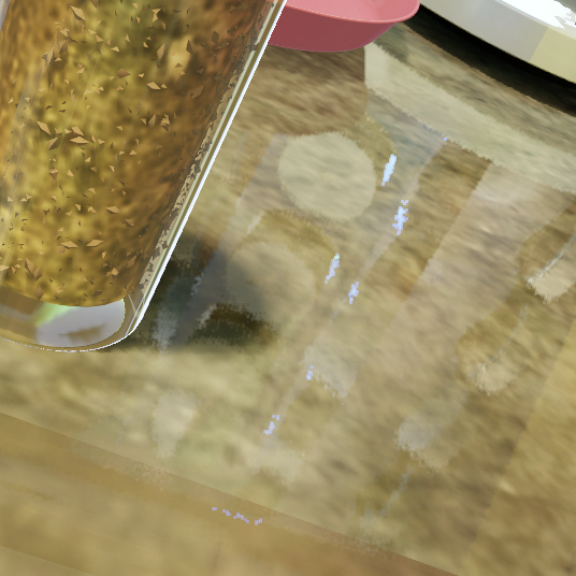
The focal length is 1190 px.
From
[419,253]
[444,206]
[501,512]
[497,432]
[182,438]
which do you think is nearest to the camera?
[182,438]

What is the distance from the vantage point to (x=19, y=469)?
181mm

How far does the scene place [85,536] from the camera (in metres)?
0.18

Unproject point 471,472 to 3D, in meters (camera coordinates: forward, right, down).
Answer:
(0.231, 0.036, 0.036)

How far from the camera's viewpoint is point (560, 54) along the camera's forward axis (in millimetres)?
459

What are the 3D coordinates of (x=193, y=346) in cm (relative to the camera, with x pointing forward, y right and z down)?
(22.6, -1.8, 1.1)

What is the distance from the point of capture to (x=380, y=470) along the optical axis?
0.22m

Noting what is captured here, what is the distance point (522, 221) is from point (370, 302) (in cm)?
10.2

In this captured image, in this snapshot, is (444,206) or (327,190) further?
(444,206)

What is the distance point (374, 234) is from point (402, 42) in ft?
0.57

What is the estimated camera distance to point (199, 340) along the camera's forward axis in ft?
0.75

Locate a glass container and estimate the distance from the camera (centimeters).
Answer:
[42,141], 18.3 centimeters

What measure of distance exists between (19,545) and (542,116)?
330 mm

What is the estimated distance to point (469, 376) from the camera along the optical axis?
263 mm

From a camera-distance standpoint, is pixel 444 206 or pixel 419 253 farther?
pixel 444 206

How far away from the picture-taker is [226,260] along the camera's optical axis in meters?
0.26

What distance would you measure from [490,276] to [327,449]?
0.11 metres

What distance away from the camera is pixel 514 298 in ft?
1.01
